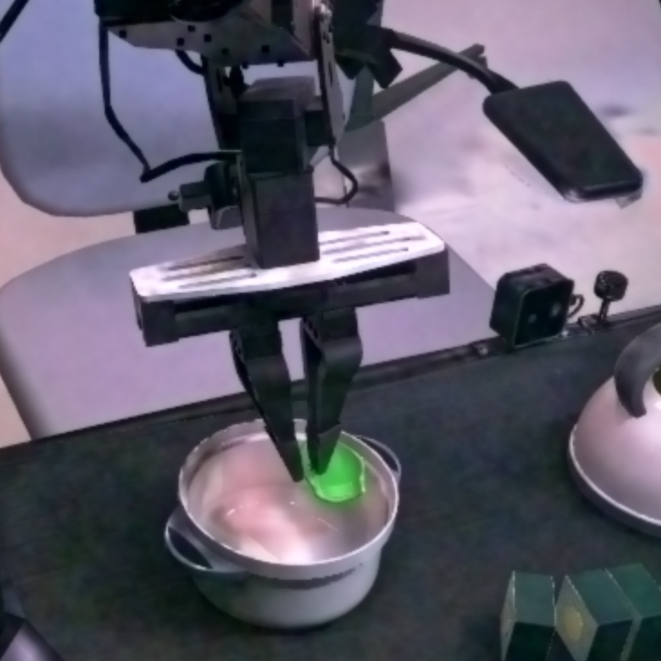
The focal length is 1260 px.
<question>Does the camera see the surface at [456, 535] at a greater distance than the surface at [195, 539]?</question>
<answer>Yes</answer>
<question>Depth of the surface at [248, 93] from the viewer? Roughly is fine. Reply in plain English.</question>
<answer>The surface at [248, 93] is at a depth of 59 centimetres.</answer>
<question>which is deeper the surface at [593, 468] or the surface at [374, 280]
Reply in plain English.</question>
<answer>Looking at the surface at [593, 468] and the surface at [374, 280], the one further back is the surface at [593, 468].</answer>
